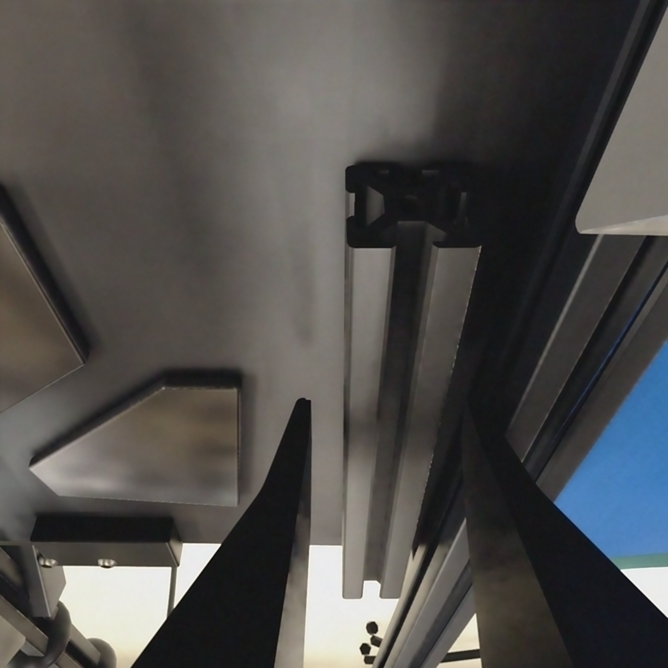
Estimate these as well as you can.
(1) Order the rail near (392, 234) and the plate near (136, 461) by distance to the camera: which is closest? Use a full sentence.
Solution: In the comparison between the rail near (392, 234) and the plate near (136, 461), the closer to the camera is the rail.
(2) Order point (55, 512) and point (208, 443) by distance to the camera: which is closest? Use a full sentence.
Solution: In the comparison between point (55, 512) and point (208, 443), the closer to the camera is point (208, 443).
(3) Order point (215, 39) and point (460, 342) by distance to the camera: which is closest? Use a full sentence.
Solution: In the comparison between point (215, 39) and point (460, 342), the closer to the camera is point (215, 39).
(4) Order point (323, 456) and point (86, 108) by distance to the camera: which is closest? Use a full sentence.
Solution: In the comparison between point (323, 456) and point (86, 108), the closer to the camera is point (86, 108).
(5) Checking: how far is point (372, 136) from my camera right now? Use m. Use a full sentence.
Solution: The estimated depth of point (372, 136) from the camera is 0.099 meters.
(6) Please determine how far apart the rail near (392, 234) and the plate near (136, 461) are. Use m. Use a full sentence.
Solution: distance from the rail near (392, 234) to the plate near (136, 461) is roughly 0.111 meters
